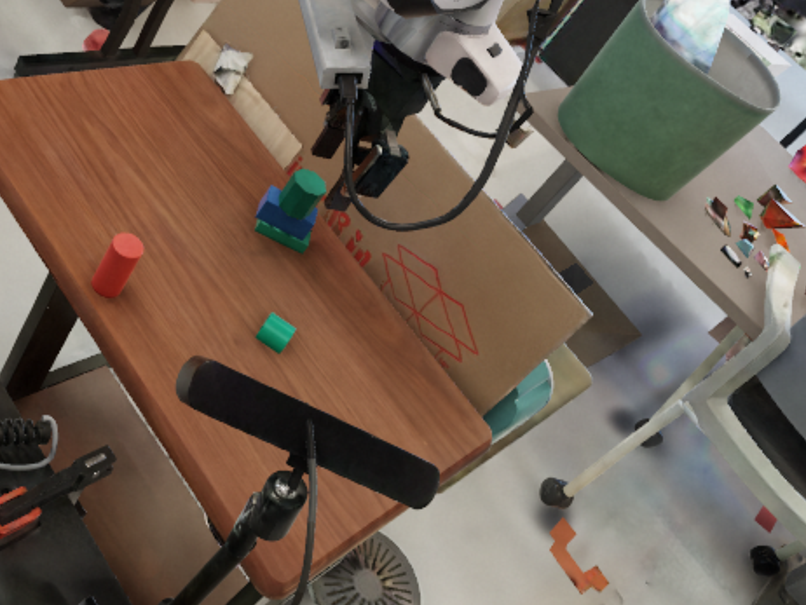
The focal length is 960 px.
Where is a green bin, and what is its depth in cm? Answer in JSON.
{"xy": [635, 128], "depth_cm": 191.4}
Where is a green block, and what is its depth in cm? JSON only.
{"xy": [311, 194], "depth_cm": 101.4}
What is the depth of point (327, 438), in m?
0.56
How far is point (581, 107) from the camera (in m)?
1.99
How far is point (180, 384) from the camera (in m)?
0.55
